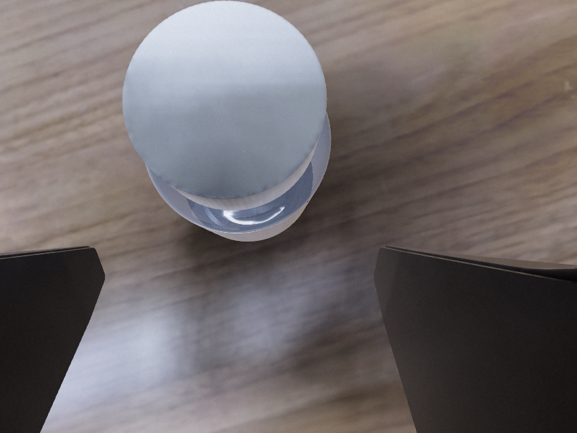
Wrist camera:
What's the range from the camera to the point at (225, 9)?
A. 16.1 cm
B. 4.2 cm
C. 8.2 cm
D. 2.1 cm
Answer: C
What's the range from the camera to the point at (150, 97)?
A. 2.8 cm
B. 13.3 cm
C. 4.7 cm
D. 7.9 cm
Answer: D
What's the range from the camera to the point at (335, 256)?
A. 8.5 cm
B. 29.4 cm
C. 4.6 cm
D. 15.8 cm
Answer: D
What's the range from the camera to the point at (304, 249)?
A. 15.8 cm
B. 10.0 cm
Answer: A
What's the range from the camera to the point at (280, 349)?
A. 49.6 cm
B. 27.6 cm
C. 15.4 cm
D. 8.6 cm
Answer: C
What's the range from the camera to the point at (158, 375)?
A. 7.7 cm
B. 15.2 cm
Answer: B
